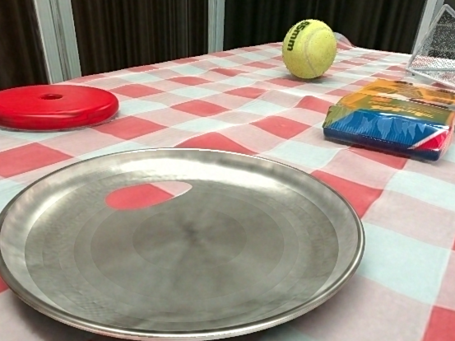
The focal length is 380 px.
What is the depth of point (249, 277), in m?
0.138
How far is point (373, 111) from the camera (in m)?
0.268
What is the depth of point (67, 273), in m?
0.132
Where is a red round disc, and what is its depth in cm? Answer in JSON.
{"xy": [48, 112], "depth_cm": 25.8}
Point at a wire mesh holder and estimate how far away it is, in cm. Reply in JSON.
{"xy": [449, 11], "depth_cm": 53.1}
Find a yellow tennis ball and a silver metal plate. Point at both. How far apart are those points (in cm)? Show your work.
Yellow tennis ball: pixel (303, 44), depth: about 43.7 cm
Silver metal plate: pixel (73, 256), depth: about 14.2 cm
Offset across the image: about 25.4 cm
Depth offset = 43.7 - 14.2 = 29.5 cm
Distance = sqrt(offset across the image^2 + depth offset^2) = sqrt(25.4^2 + 29.5^2) = 38.9 cm
